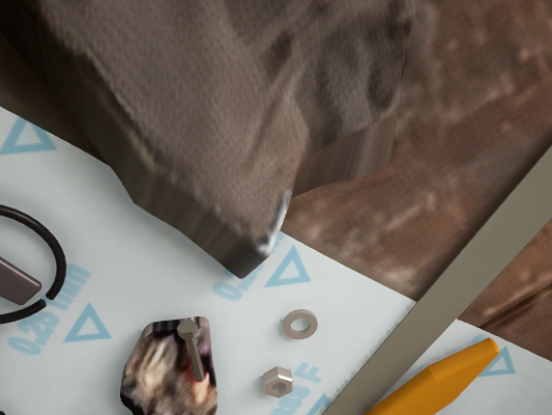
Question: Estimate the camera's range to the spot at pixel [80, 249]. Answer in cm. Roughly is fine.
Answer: Approx. 25 cm

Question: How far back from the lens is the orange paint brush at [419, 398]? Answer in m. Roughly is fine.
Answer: Approx. 0.29 m

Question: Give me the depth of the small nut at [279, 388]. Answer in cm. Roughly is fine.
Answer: Approx. 29 cm

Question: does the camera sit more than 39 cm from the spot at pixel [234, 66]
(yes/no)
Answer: No

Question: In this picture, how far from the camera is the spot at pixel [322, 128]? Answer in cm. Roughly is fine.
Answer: Approx. 22 cm

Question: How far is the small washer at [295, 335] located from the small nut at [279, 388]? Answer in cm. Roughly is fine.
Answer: Approx. 3 cm

